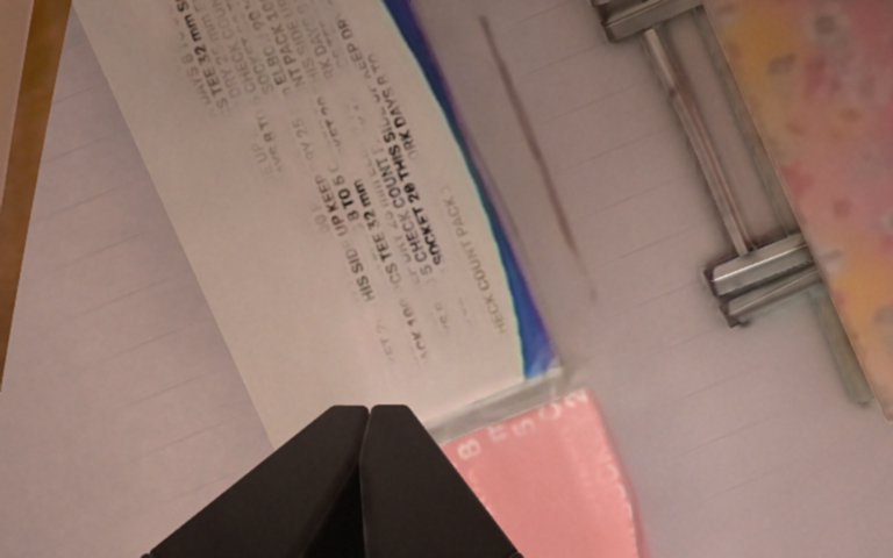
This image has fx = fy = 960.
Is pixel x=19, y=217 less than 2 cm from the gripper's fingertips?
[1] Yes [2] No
2

